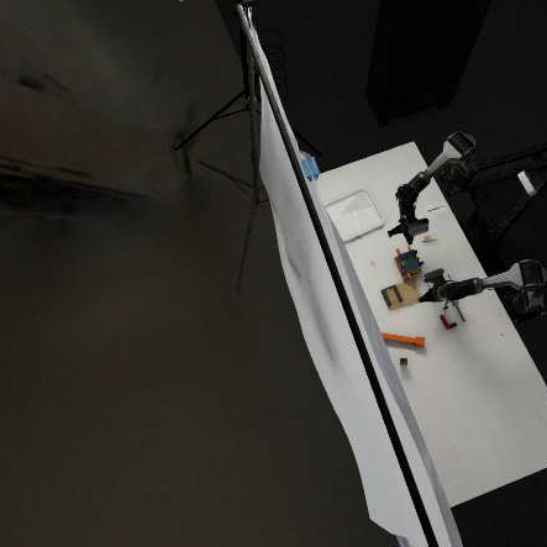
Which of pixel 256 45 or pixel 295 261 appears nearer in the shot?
pixel 256 45

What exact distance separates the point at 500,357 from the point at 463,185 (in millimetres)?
737

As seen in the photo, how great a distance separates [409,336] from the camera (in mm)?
2126

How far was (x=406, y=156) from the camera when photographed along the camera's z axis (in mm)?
2388

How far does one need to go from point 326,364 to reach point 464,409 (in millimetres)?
590

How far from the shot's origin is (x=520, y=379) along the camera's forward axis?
6.709 feet

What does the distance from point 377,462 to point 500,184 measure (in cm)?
129.2

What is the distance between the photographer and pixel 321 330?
7.131ft

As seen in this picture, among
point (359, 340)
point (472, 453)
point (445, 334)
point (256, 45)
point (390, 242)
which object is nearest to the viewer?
point (359, 340)

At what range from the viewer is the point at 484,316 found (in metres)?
2.132

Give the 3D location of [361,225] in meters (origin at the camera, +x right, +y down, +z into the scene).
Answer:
(0.374, -0.205, 2.288)

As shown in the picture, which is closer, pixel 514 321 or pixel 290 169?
pixel 290 169

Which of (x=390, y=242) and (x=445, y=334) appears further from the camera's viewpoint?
(x=390, y=242)

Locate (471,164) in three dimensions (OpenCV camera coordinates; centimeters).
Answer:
(78.8, -43.3, 212.8)

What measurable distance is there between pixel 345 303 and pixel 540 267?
2.909 feet

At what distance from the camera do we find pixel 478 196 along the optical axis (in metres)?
2.325

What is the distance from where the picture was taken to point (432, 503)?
1.157m

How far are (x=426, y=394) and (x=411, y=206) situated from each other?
2.348 feet

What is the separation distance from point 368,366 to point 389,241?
3.768 feet

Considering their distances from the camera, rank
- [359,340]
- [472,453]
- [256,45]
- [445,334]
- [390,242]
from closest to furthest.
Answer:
[359,340] < [256,45] < [472,453] < [445,334] < [390,242]

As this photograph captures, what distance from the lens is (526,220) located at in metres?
2.265

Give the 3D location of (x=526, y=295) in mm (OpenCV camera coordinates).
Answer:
(942, 83, 1984)

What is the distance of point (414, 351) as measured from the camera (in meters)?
2.106
